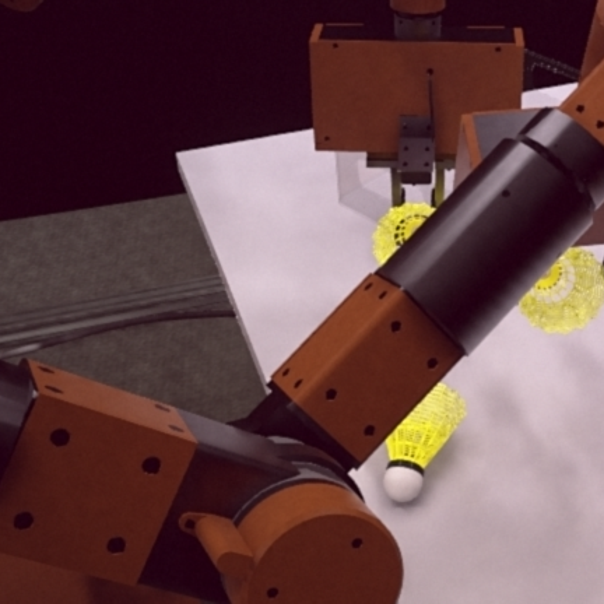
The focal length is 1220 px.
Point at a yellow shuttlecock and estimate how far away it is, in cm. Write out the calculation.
Position in the image: (552, 273)
Endpoints: (540, 326), (600, 262)
Size in the image = √((600 − 540)² + (326 − 262)²) = 88 px
Physical size ≈ 6.1 cm
Distance from the camera = focal length × physical size ÷ size in the image = 1220 × 6.1 ÷ 88 = 84.6 cm
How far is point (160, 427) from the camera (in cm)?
44.9
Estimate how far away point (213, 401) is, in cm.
182.4
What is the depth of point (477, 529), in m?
0.826
